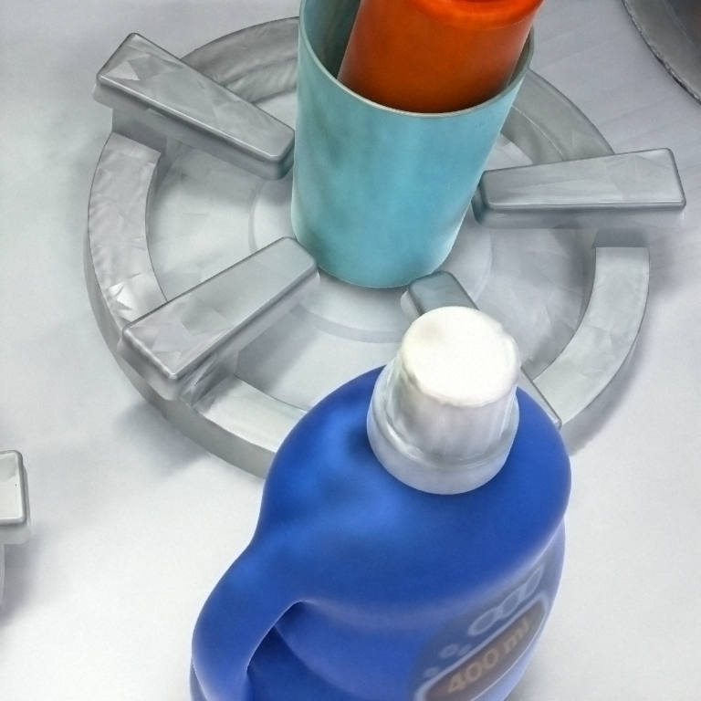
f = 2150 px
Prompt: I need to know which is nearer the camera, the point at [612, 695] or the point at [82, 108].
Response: the point at [612, 695]

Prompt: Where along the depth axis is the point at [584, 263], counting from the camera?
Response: 50.9 cm

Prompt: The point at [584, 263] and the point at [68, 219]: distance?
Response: 12.2 cm

